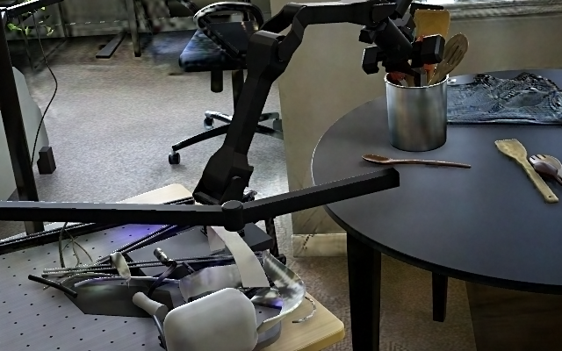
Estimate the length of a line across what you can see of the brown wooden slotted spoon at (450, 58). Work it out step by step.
Physical size ≈ 11.4 cm
Endpoints: (439, 81), (463, 34)
Apparent size = sqrt((463 - 439)^2 + (81 - 34)^2) = 53 px
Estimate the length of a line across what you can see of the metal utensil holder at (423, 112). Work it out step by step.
Physical size ≈ 13.0 cm
Endpoints: (388, 112), (446, 113)
Apparent size = sqrt((446 - 388)^2 + (113 - 112)^2) = 58 px
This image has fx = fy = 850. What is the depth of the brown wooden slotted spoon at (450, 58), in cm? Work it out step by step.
Depth = focal length * physical size / apparent size = 850 * 11.4 / 53 = 182.8 cm
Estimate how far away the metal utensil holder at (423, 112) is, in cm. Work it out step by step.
Depth = focal length * physical size / apparent size = 850 * 13.0 / 58 = 190.5 cm
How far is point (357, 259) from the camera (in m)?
1.769
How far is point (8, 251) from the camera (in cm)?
169.5
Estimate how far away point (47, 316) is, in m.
1.490
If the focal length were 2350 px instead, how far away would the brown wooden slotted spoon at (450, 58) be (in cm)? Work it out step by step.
Depth = focal length * physical size / apparent size = 2350 * 11.4 / 53 = 505.5 cm
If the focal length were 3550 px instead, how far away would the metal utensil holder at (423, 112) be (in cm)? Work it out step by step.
Depth = focal length * physical size / apparent size = 3550 * 13.0 / 58 = 795.7 cm
